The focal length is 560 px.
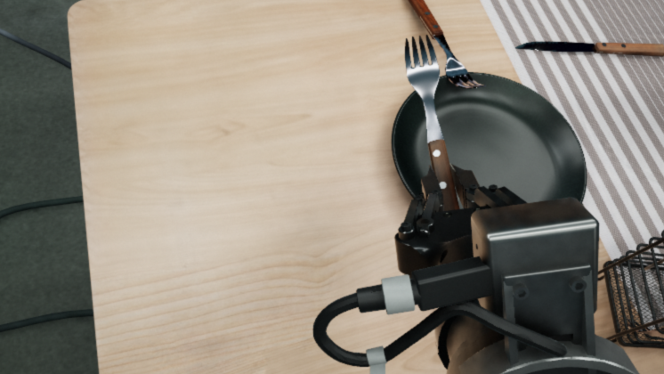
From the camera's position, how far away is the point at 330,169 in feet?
1.905

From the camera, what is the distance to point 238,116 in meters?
0.594

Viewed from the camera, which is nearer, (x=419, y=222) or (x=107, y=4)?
(x=419, y=222)

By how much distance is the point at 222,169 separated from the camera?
1.844 feet

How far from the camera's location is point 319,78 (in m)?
0.633

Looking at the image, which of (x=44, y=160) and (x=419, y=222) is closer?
(x=419, y=222)

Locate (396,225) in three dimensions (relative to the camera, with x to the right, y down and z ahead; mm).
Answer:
(65, 39, 562)

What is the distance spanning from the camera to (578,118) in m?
0.661

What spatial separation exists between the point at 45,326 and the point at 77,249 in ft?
0.505

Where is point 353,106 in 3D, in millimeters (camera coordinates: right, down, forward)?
(24, -90, 623)

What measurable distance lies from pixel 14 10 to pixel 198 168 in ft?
3.576

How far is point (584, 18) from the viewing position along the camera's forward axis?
2.441 feet

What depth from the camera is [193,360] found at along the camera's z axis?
1.558 feet

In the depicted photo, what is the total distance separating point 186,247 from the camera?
0.520m

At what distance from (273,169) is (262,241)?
0.080 meters

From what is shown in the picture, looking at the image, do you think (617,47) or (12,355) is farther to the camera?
(12,355)

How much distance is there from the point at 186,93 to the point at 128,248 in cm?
18.2
